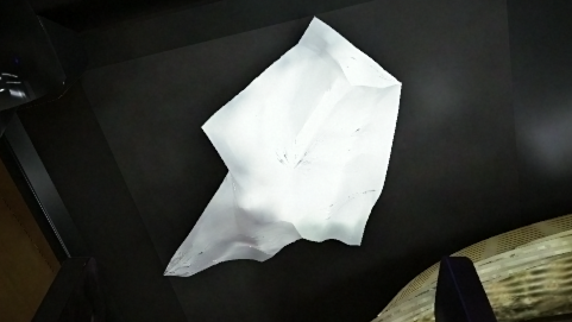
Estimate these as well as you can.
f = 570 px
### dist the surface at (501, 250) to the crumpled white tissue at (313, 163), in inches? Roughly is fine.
3 inches.

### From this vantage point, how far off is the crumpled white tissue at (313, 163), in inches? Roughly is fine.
8 inches.

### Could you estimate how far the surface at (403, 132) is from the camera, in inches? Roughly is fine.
9 inches.

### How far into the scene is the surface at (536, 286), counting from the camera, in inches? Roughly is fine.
10 inches.

